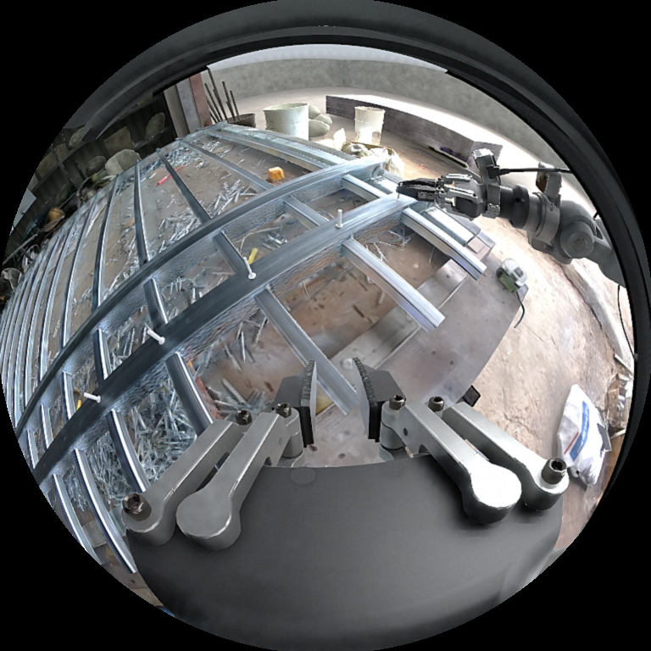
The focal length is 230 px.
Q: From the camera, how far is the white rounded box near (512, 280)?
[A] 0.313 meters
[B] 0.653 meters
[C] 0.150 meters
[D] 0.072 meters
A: A
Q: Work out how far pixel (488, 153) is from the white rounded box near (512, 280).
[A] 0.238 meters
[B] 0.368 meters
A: A
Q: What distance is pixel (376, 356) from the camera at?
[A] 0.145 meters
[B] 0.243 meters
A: B
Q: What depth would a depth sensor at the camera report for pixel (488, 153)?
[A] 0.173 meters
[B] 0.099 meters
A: A
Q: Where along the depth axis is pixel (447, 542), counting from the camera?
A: 0.022 meters.
